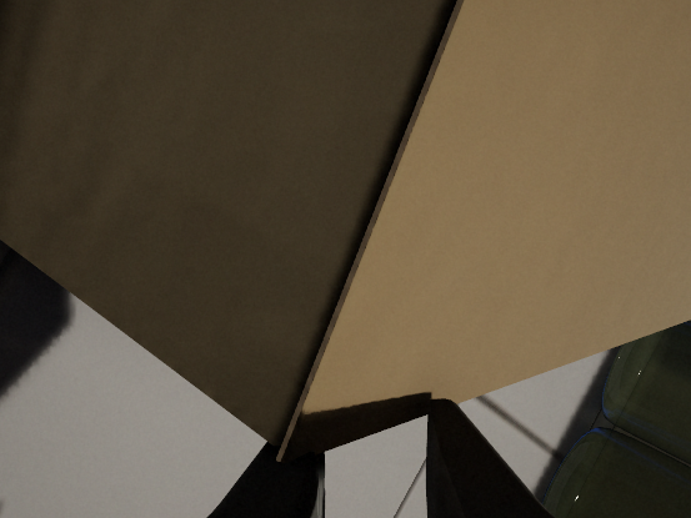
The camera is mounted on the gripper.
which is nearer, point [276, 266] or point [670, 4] Point [276, 266].
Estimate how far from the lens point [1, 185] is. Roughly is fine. 12 cm.
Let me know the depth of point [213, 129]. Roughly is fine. 10 cm.
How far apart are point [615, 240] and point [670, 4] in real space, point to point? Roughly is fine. 4 cm.
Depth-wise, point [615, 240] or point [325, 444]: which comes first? Point [325, 444].
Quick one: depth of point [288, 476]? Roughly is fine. 9 cm.
